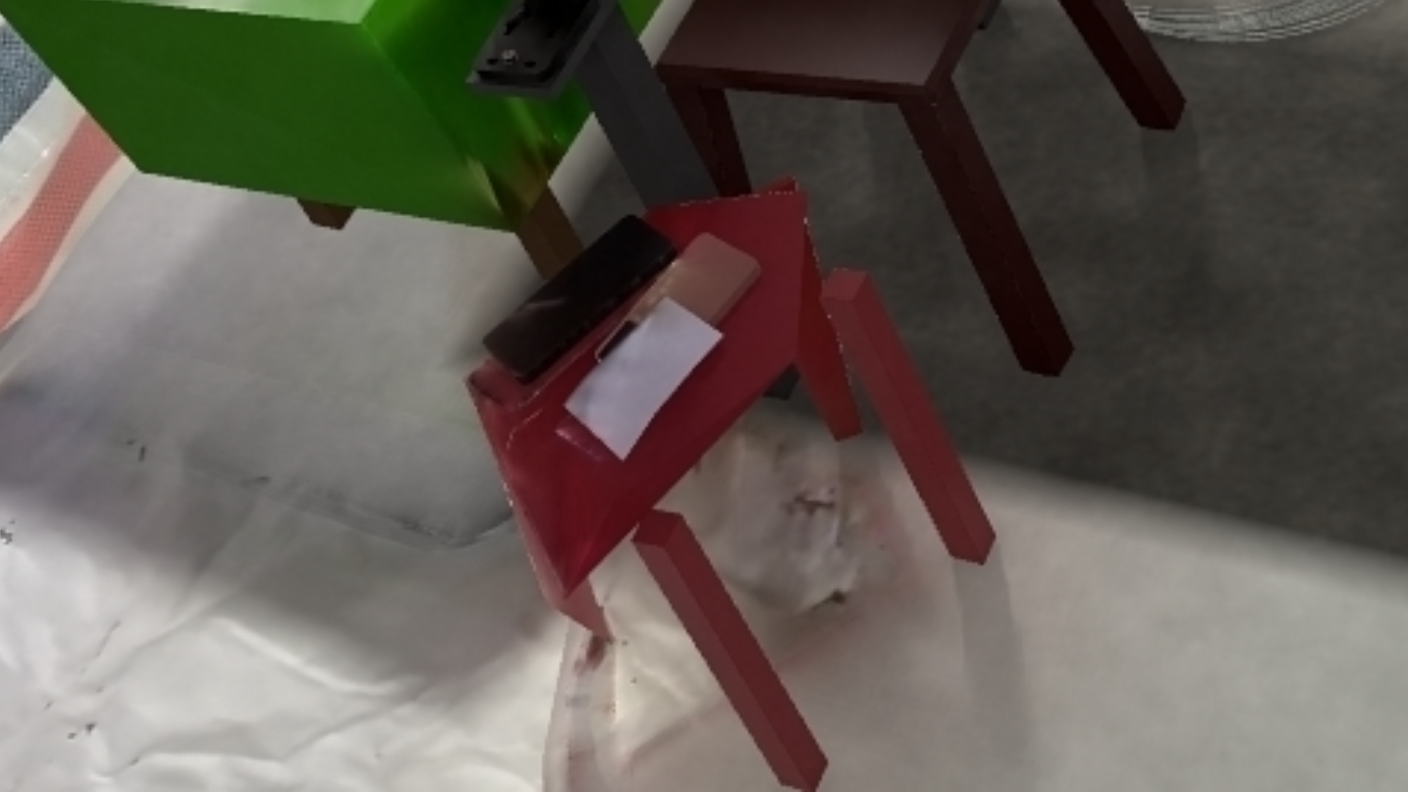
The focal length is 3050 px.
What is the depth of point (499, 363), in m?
2.315
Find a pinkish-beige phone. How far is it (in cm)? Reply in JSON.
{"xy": [714, 281], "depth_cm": 228.0}
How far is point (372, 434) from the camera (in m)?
2.735
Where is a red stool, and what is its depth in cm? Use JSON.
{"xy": [590, 504], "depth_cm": 218.4}
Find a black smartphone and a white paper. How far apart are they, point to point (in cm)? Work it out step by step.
Black smartphone: at (593, 287), depth: about 232.3 cm
White paper: at (661, 343), depth: about 225.1 cm
Offset across the image: about 6.4 cm
Depth offset = 232.3 - 225.1 = 7.2 cm
Distance = sqrt(offset across the image^2 + depth offset^2) = sqrt(6.4^2 + 7.2^2) = 9.6 cm
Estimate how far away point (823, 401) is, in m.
2.571
